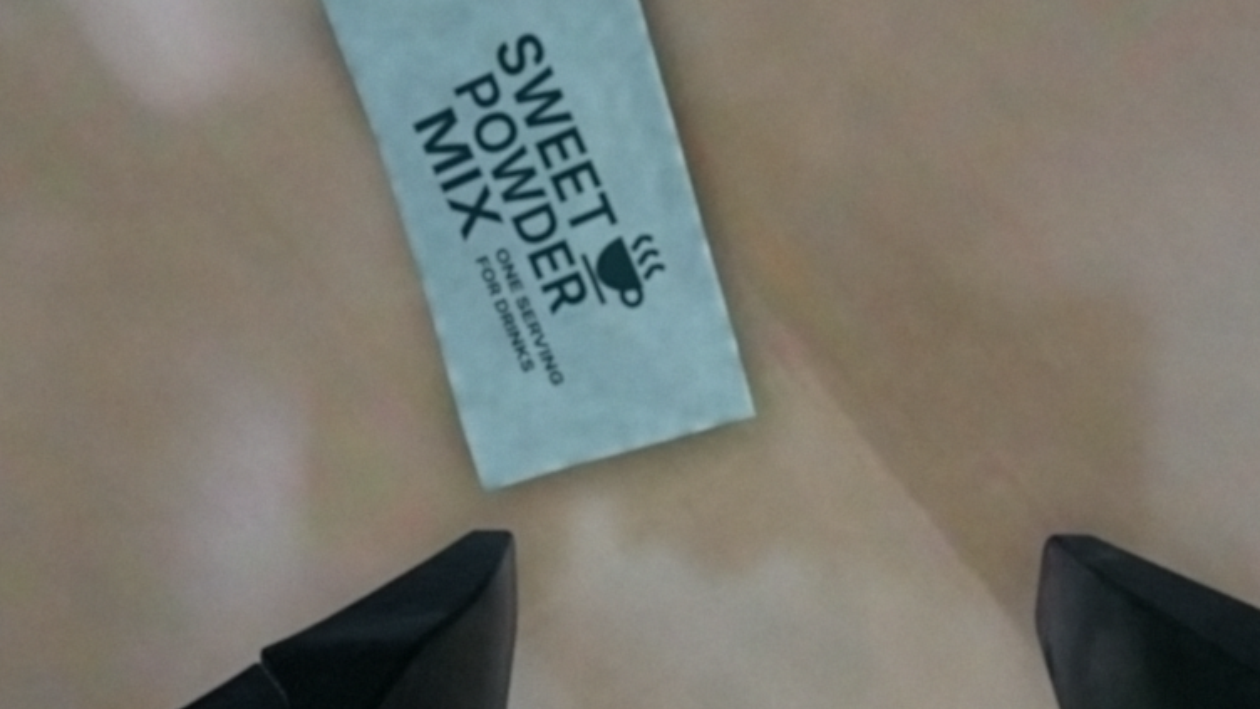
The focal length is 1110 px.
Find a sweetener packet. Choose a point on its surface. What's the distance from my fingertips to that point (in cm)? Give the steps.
Where the fingertips would meet: pixel (791, 586), depth ≈ 10.8 cm
Sweetener packet: pixel (515, 223), depth ≈ 12.6 cm
Ahead = object depth − fingertip depth = 12.6 − 10.8 = 1.8 cm
Right of the fingertips ≈ -2.9 cm
Down from the fingertips ≈ -3.7 cm
Straight-line distance = √(ahead² + right² + down²) = √(1.8² + (-2.9)² + (-3.7)²) = 5.0 cm
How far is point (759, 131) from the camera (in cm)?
12.7
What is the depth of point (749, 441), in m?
0.132
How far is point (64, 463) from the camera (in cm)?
13.4
